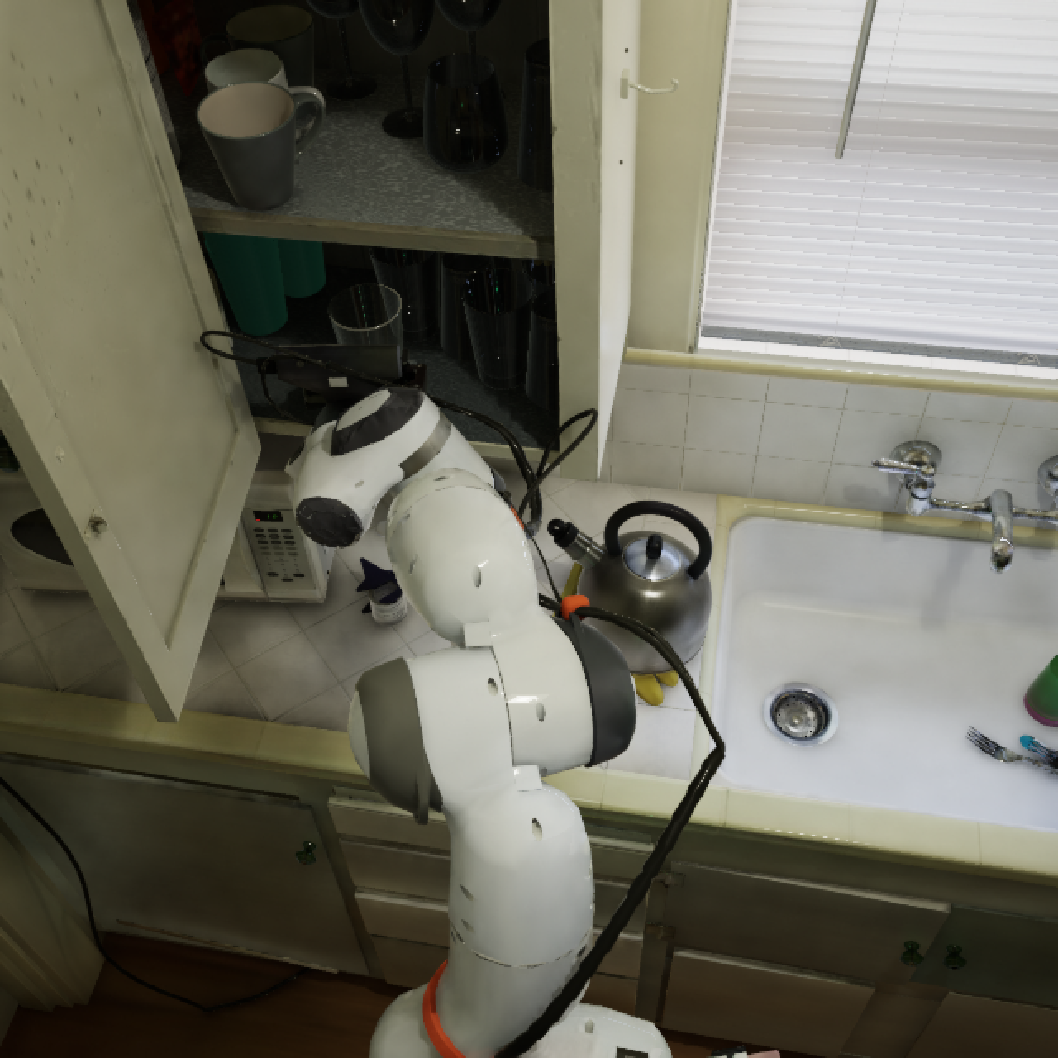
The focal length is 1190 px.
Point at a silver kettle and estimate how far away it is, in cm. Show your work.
Position in the image: (604, 576)
Endpoints: (603, 537), (712, 603)
Apparent size = √((712 − 603)² + (603 − 537)²) = 127 px
Real size ≈ 17.5 cm
Depth = focal length × real size / apparent size = 1190 × 17.5 / 127 = 164.0 cm
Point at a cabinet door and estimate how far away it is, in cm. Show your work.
Position in the image: (729, 916)
Endpoints: (664, 903), (930, 944)
Apparent size = √((930 − 664)² + (944 − 903)²) = 269 px
Real size ≈ 37.0 cm
Depth = focal length × real size / apparent size = 1190 × 37.0 / 269 = 163.7 cm
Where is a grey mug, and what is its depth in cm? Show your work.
Position in the image: (253, 116)
Endpoints: (216, 163), (324, 109)
Apparent size = √((324 − 216)² + (163 − 109)²) = 121 px
Real size ≈ 12.6 cm
Depth = focal length × real size / apparent size = 1190 × 12.6 / 121 = 123.9 cm
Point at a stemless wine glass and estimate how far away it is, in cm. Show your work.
Position in the image: (453, 114)
Endpoints: (466, 52), (466, 173)
Apparent size = 173 − 52 = 121 px
Real size ≈ 12.3 cm
Depth = focal length × real size / apparent size = 1190 × 12.3 / 121 = 121.0 cm
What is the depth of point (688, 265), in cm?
155.9
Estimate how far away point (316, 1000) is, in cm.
227.1
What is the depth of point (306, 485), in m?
1.18
